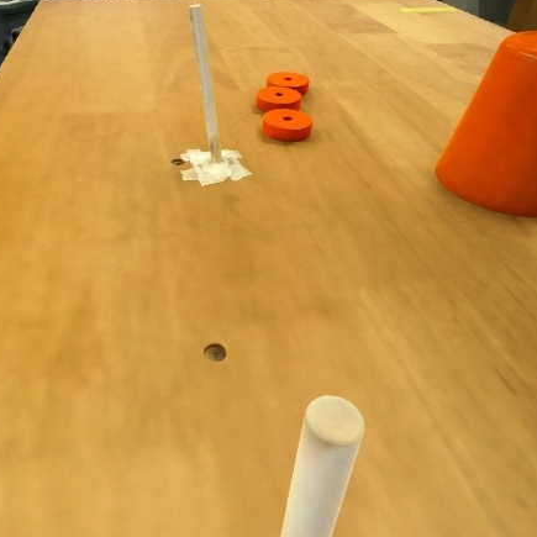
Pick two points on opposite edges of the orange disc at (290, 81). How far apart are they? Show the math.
Real size ≈ 3.7 cm
Edges: (268, 76), (308, 86)
Size in pixels = √((308 - 268)² + (86 - 76)²) = 41 px
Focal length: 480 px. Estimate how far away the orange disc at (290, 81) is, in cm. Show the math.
Depth = focal length · real size / size in pixels = 480 · 3.7 / 41 = 43.3 cm
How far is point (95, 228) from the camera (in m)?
0.26
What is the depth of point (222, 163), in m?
0.31
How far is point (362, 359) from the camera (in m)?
0.19
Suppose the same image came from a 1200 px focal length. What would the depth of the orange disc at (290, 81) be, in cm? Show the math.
Depth = focal length · real size / size in pixels = 1200 · 3.7 / 41 = 108.3 cm
